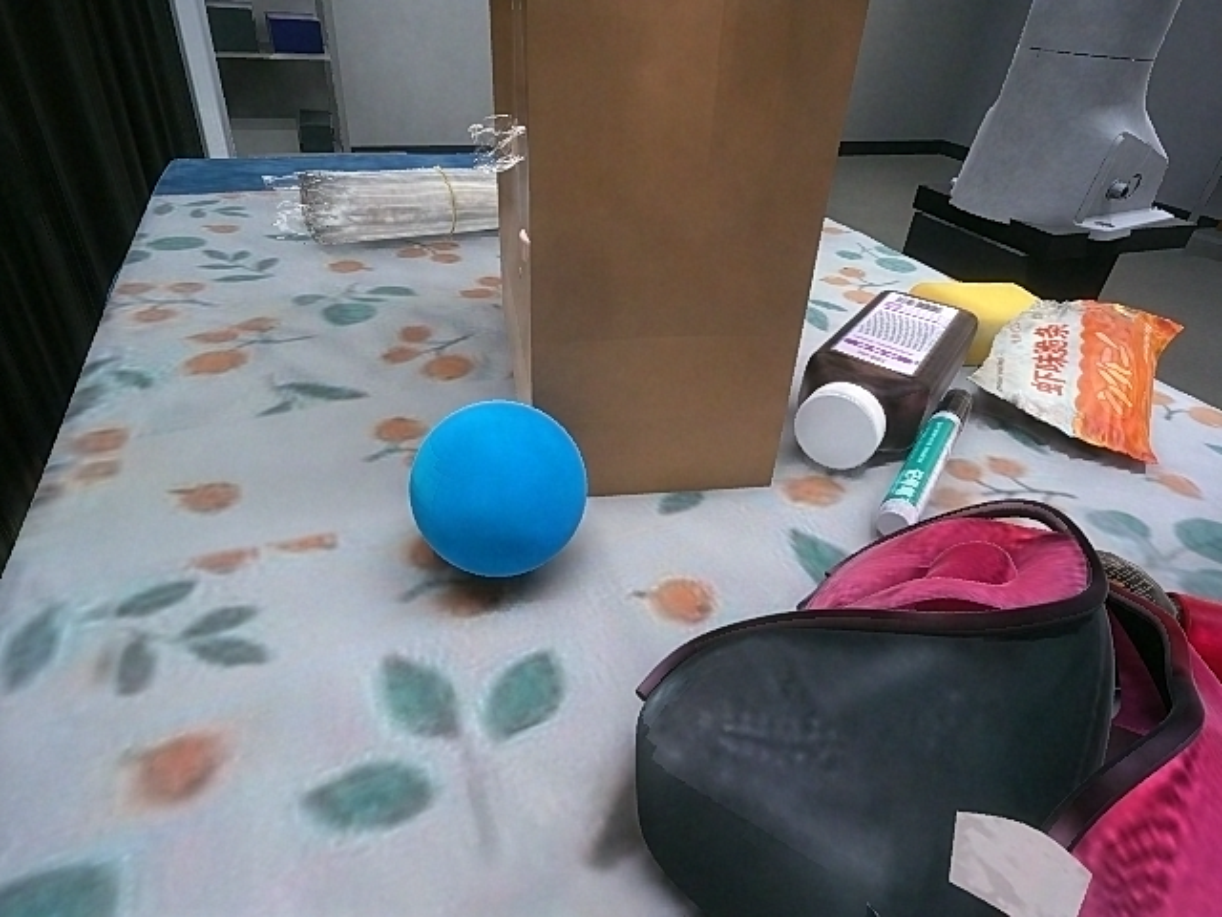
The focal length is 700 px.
Q: Which is nearer to the camera, would you say: the blue ball at pixel (508,512) or the marker pen at pixel (909,497)?
A: the blue ball
Q: Measure the width of the blue ball at pixel (508,512) from the image.
A: 6.0 cm
Q: Give the depth of the dark brown bottle at pixel (911,337) relative to the camera.
A: 37.1 cm
